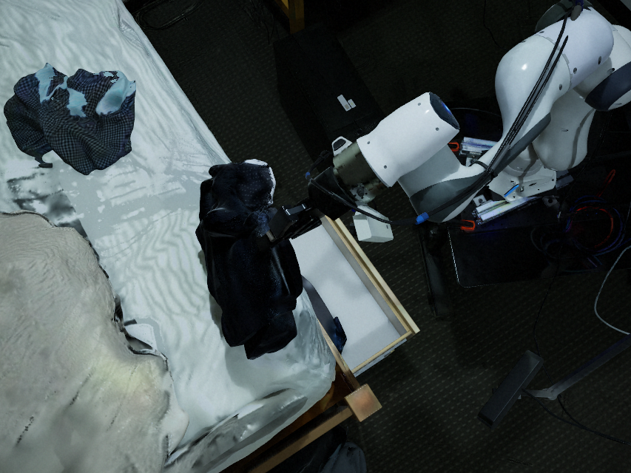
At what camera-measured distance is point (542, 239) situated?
1645 millimetres

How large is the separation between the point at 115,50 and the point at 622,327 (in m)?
2.171

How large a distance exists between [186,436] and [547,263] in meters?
1.120

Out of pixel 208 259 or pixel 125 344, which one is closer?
pixel 208 259

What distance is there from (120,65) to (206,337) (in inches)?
28.27

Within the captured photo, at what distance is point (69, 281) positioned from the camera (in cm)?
106.7

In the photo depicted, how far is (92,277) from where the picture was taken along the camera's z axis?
1135mm

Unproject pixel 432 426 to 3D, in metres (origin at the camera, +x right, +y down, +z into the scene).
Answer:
(0.462, 0.754, 2.197)

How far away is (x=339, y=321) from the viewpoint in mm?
1974

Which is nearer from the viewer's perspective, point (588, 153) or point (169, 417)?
point (169, 417)

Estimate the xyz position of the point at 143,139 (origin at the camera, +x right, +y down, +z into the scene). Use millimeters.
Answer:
(-400, -227, 1269)

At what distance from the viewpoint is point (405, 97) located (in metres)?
2.629

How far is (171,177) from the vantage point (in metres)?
1.239

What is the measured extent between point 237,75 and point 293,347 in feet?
6.129

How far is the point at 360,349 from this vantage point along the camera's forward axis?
77.96 inches

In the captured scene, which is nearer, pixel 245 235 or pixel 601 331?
pixel 245 235

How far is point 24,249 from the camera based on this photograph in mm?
1072

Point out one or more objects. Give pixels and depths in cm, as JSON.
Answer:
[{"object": "black cloth", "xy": [260, 304], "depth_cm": 93.5}, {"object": "black box", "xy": [298, 108], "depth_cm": 229.5}, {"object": "dark checked cloth", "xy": [90, 123], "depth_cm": 124.1}]
